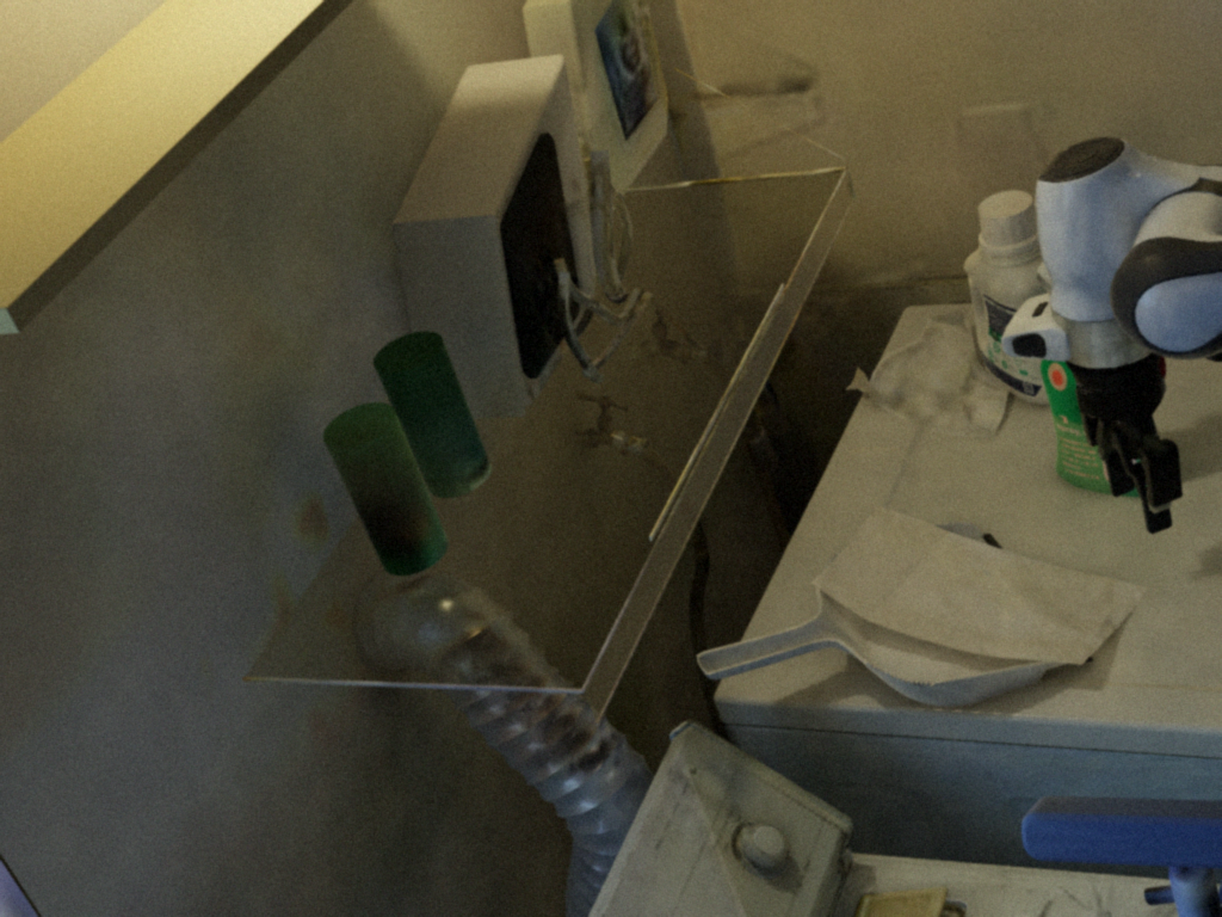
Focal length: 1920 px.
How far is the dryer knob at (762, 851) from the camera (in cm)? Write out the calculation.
Physical span ≈ 4.5 cm
Endpoints: (762, 823), (762, 877)
Apparent span = 877 − 823 = 54 px
Depth = focal length × physical span ÷ apparent span = 1920 × 4.5 ÷ 54 = 160.0 cm
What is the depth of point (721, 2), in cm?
229.1
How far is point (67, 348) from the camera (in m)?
1.428
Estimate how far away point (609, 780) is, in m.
1.703
